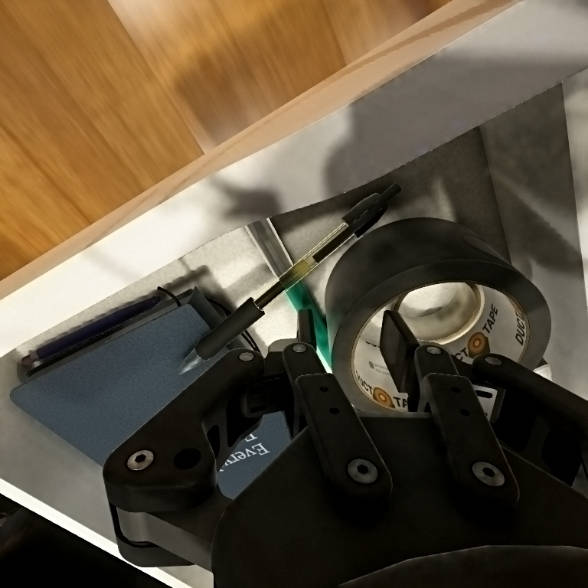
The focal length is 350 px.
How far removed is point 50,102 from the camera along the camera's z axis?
1.911ft

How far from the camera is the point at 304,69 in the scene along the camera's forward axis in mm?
563

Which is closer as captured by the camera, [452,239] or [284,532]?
[284,532]

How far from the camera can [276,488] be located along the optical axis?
73 mm

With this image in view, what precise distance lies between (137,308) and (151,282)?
0.055ft

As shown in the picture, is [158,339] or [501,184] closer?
[501,184]

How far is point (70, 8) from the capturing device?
518 millimetres

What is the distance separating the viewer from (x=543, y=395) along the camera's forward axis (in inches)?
4.02

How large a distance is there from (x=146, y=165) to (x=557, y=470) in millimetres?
699

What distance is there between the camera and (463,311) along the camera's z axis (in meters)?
0.190

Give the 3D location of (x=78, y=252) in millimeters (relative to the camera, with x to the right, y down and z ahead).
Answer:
(-66, -13, 108)

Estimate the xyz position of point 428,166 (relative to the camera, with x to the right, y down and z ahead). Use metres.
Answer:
(0.063, -0.060, 0.165)

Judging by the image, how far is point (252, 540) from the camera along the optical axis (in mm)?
63

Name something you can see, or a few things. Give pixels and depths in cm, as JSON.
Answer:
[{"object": "dark blue pen", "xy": [126, 311], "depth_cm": 19.7}]

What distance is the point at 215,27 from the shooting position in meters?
0.532

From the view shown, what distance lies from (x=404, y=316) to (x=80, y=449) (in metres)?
0.221

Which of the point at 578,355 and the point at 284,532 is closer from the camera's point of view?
the point at 284,532

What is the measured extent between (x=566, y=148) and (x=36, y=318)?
18.0cm
